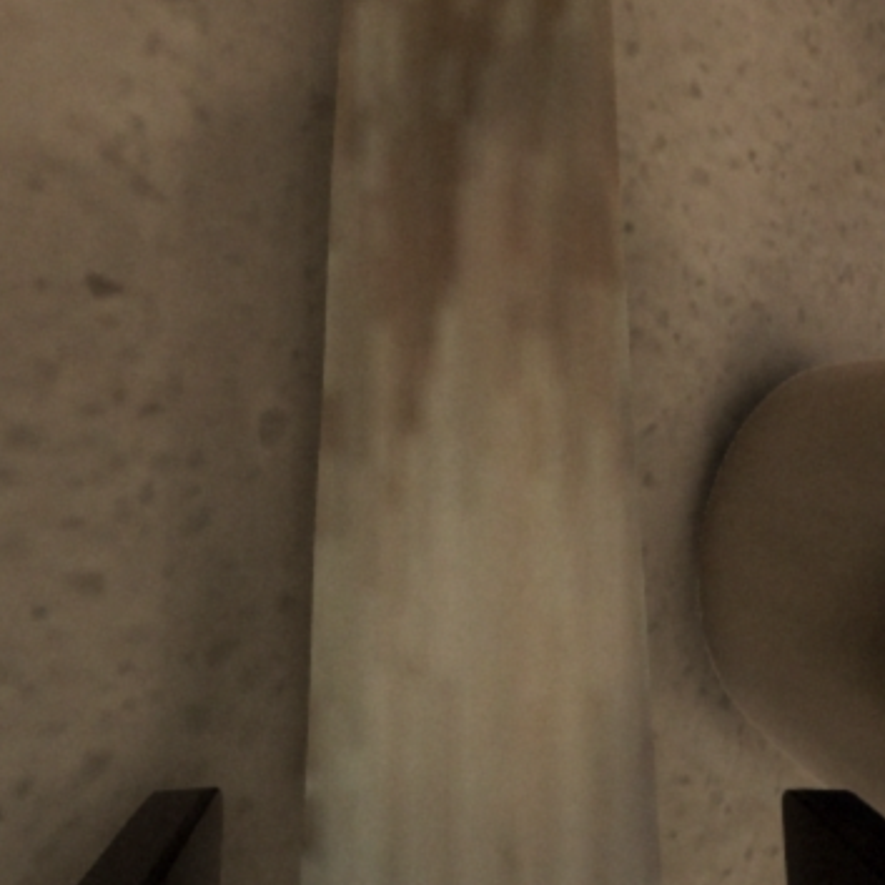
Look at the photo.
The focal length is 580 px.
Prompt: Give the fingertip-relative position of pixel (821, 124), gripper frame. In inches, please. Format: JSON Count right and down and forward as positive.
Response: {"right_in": 3.0, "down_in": -4.6, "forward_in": 1.8}

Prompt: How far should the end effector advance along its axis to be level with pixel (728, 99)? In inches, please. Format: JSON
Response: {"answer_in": 1.3}

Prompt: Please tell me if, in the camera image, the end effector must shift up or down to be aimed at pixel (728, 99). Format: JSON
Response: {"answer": "up"}

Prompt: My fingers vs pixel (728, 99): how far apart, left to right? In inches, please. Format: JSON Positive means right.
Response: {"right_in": 2.0}

